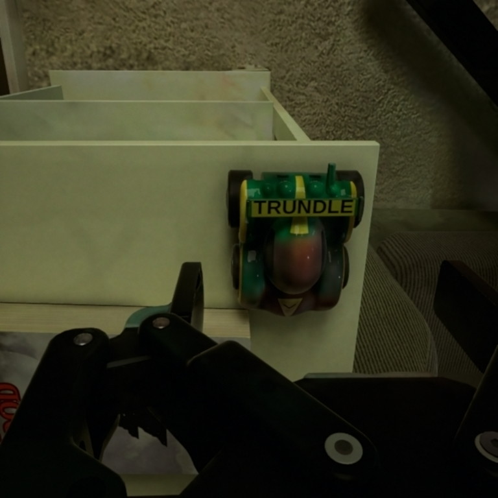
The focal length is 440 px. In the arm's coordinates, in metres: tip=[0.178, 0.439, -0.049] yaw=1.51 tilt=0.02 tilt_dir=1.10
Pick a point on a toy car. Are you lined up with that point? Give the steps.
Toy car: at (305, 220)
Spot straight below the gripper: (306, 244)
Gap right in the picture ≈ -0.001 m
Gap up in the picture ≈ 0.009 m
Picture right, in the arm's axes = (cos(yaw), sin(yaw)) = (cos(1.51), sin(1.51)) = (0.061, 0.998)
Picture up, in the arm's axes = (-sin(yaw), cos(yaw)) = (-0.998, 0.061)
Move = gap right · picture right + gap up · picture up = -0.001 · (0.061, 0.998) + 0.009 · (-0.998, 0.061) = (-0.009, 0.000) m
New position = tip + move = (0.178, 0.439) + (-0.009, 0.000) = (0.169, 0.439) m
Length of the move = √((-0.009)² + 0.000²) = 0.009 m
Lined up (within 0.02 m)? 0.009 < 0.02, so yes
